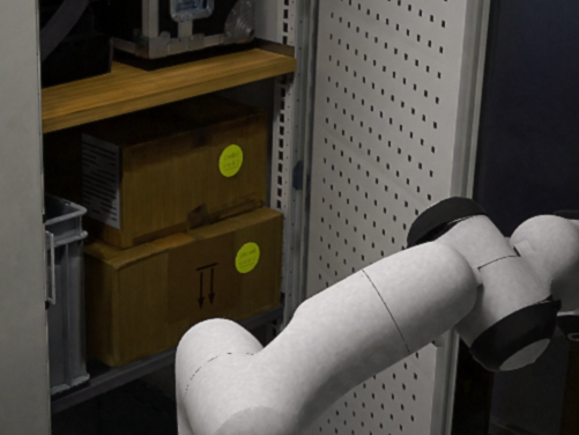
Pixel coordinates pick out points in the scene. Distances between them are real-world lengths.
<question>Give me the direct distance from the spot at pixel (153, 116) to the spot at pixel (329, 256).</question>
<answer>Approx. 0.4 metres</answer>
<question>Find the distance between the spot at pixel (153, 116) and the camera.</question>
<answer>Approx. 2.5 metres</answer>
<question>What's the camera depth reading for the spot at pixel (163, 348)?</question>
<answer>Approx. 2.4 metres</answer>
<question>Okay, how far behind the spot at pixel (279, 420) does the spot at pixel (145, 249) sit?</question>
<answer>Approx. 1.0 metres</answer>
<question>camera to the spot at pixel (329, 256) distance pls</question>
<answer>Approx. 2.4 metres</answer>
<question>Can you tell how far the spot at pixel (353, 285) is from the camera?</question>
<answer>Approx. 1.5 metres</answer>
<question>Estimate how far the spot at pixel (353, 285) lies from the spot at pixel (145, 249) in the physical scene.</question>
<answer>Approx. 1.0 metres</answer>
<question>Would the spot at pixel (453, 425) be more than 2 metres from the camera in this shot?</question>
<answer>Yes</answer>
